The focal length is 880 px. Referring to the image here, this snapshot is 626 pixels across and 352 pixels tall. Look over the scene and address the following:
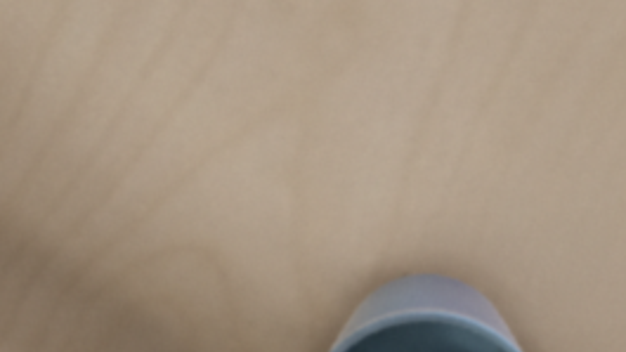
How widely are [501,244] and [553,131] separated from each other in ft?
0.112

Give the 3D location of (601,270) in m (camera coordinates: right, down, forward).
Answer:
(0.079, 0.026, 0.234)

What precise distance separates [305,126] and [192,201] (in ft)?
0.123

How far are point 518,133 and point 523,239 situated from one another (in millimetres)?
30

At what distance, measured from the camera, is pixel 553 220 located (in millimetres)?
232

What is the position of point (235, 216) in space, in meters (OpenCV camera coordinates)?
(-0.020, 0.011, 0.243)

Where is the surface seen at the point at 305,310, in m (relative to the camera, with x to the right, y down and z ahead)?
(-0.001, 0.037, 0.248)

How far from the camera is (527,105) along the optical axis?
0.225m

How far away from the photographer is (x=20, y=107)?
0.243 metres

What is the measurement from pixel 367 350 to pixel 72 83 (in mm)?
107

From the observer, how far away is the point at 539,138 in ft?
0.745

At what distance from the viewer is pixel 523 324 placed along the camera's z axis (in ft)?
0.790

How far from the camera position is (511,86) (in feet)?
0.737

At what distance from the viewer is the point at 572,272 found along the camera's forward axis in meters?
0.235

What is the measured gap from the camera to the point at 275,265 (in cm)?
24.5

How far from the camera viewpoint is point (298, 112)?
23.4 centimetres
